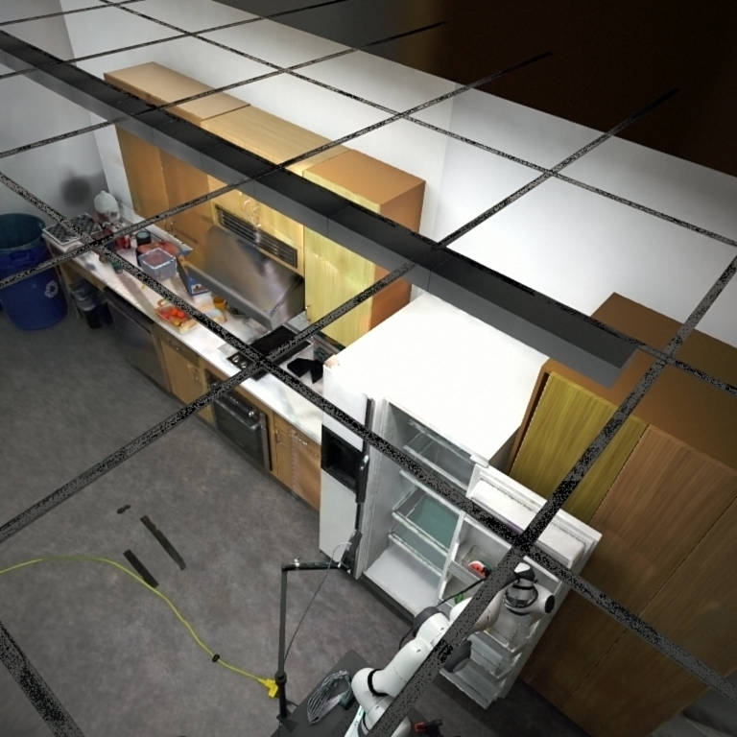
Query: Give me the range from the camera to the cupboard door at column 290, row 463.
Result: approx. 3.9 m
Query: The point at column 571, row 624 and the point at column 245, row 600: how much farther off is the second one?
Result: approx. 0.9 m
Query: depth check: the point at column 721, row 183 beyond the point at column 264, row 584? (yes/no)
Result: no
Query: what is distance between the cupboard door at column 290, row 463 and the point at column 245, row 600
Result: approx. 0.9 m
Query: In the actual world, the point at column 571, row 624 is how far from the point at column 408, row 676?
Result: approx. 1.2 m
